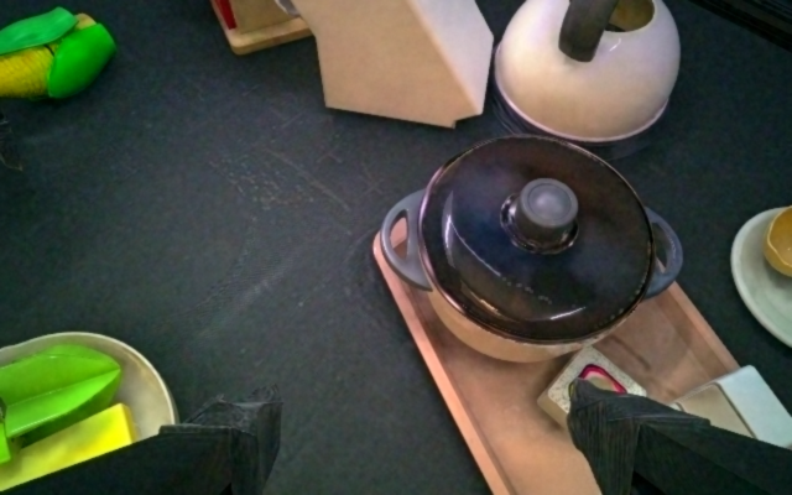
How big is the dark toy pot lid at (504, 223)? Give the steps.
Physical size ~ 11.4 cm
Endpoints: (427, 185), (644, 294)
Size in the image = sqrt((644 - 427)**2 + (294 - 185)**2) = 243 px
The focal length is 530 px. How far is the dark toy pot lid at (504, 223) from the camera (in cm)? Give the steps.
Distance from the camera = focal length * physical size / size in the image = 530 * 11.4 / 243 = 24.9 cm
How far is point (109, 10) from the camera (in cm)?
41.7
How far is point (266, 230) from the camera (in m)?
0.331
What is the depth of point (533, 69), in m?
0.337
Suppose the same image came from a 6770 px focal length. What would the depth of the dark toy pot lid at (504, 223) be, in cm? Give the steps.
Distance from the camera = focal length * physical size / size in the image = 6770 * 11.4 / 243 = 317.6 cm
